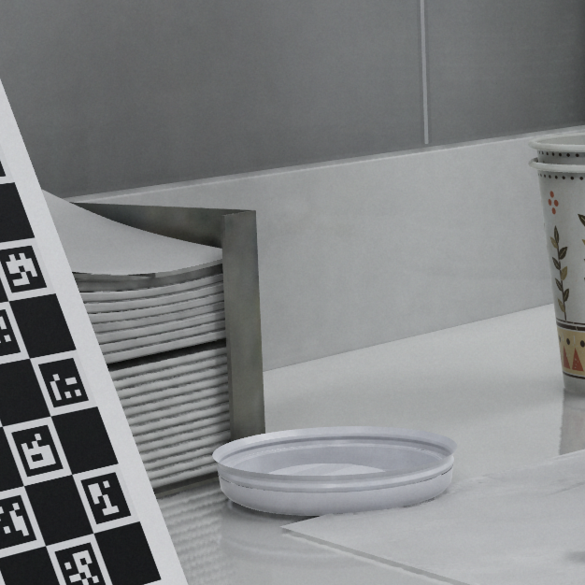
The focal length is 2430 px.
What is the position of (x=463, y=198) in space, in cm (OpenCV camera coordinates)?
(9.8, -5.4, 140.0)

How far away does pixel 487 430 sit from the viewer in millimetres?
1090

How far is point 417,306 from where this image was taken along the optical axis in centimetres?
137.2

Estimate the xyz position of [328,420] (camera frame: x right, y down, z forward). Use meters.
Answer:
(0.017, 0.060, 1.128)

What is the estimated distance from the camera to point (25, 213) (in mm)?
821

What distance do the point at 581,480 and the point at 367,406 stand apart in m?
0.207

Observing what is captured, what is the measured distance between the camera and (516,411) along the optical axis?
113.2cm

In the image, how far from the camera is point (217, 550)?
885 millimetres

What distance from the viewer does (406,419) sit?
1.124 metres

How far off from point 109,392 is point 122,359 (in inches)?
5.80

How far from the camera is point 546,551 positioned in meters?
0.857

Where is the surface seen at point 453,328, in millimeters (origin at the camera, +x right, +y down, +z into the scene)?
(92, 21, 1394)

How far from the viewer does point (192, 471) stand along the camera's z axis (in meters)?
0.998

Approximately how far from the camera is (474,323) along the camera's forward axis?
1.408 meters
